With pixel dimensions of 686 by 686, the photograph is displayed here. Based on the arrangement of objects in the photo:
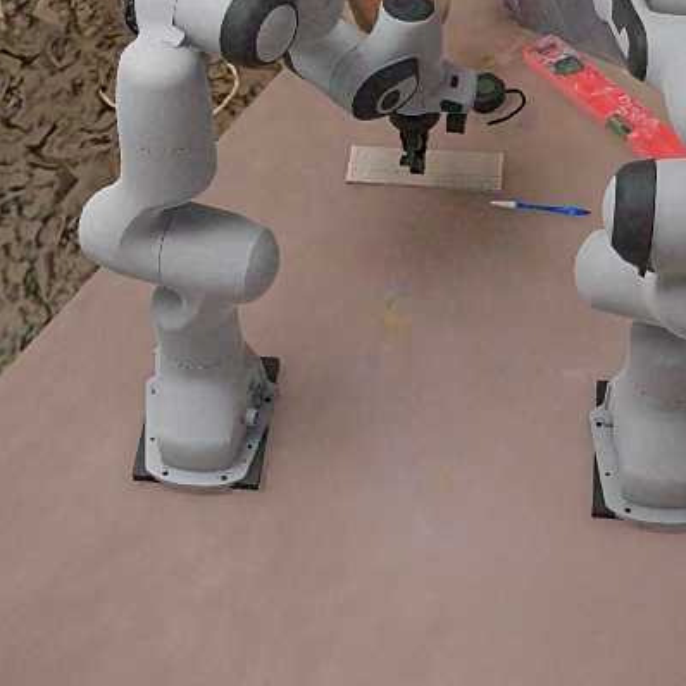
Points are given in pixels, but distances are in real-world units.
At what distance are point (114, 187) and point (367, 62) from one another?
389 millimetres

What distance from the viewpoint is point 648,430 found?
6.853 ft

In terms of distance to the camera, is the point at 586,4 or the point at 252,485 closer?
the point at 252,485

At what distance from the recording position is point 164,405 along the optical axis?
2.171 metres

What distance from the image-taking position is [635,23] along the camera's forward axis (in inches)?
68.49

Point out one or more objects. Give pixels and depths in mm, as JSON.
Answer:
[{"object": "beige rectangular slab", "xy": [447, 176], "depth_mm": 2478}, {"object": "red spirit level", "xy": [562, 61], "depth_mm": 2577}]

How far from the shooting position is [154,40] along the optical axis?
1790mm

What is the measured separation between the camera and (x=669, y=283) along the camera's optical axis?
65.00 inches

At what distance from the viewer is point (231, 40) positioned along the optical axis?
69.01 inches

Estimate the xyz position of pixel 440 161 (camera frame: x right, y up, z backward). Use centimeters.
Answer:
(14.8, 27.7, -249.6)

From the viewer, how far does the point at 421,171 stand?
2.416m

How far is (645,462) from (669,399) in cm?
9.3

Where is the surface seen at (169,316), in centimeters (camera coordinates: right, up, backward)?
(-21.8, 3.4, -206.7)

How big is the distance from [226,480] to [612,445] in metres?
0.513

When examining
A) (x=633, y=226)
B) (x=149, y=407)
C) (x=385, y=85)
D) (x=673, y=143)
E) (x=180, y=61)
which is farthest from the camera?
(x=673, y=143)

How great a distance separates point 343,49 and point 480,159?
42.5cm

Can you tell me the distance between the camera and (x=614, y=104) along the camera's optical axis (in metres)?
2.516

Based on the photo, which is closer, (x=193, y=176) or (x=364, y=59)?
(x=193, y=176)
